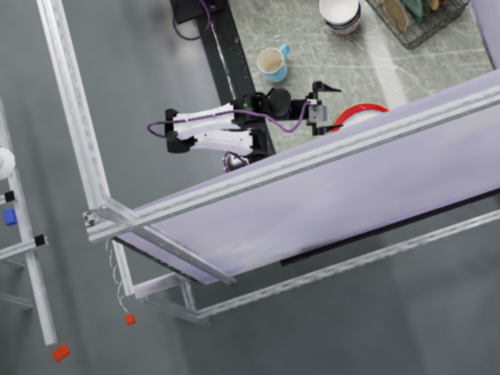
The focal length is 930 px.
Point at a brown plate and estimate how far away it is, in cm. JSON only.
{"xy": [394, 2], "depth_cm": 282.7}
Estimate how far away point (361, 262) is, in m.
3.33
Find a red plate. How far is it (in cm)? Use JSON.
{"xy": [363, 106], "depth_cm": 278.7}
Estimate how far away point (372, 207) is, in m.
2.59
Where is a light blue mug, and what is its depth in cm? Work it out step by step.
Pixel: (270, 58)
Edge pixels: (270, 80), (273, 48)
Span in the image = √((273 − 270)² + (80 − 48)²) = 32 px
Actual span ≈ 10.1 cm
Distance = focal length × actual span / span in the image = 930 × 10.1 / 32 = 293.5 cm
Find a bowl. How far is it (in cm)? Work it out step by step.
Pixel: (332, 6)
Edge pixels: (319, 5), (358, 5)
Span in the image = 358 − 319 = 39 px
Actual span ≈ 12.0 cm
Distance = focal length × actual span / span in the image = 930 × 12.0 / 39 = 286.2 cm
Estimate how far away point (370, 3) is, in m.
2.88
